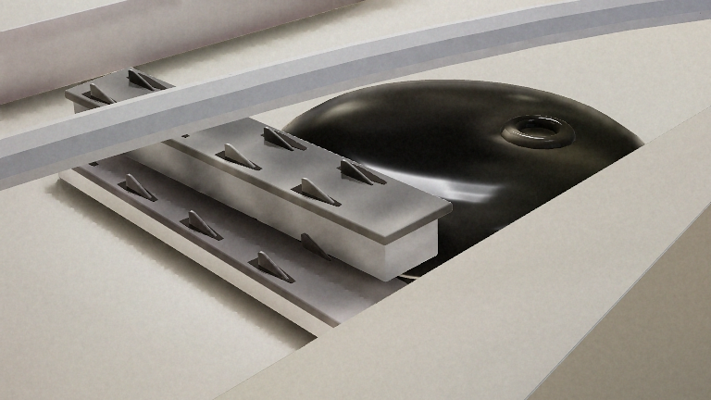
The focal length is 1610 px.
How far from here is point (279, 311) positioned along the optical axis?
0.30m

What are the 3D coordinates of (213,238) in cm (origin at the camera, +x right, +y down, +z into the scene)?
(-2.7, 0.7, 30.6)

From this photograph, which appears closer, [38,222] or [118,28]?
[38,222]

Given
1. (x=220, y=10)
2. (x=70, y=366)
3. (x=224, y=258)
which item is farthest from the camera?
(x=220, y=10)

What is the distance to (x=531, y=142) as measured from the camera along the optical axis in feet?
1.08

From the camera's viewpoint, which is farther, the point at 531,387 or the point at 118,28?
the point at 118,28

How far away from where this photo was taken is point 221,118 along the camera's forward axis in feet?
0.58

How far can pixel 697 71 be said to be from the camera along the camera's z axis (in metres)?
0.42

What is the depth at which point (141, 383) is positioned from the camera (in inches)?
10.77

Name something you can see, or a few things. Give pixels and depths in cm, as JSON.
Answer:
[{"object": "grey toothed offcut", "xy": [307, 172], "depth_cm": 30.7}]

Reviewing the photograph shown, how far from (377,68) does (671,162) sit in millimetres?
99

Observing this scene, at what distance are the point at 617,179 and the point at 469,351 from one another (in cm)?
6.4

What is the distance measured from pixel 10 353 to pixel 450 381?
4.11 inches

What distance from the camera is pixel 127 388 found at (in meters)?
0.27

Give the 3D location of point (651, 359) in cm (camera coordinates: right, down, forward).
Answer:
(2.5, 1.3, 13.4)

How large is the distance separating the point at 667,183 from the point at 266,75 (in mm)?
105

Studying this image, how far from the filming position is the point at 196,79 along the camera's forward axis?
40.6cm

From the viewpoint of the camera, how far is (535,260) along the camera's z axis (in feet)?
0.78
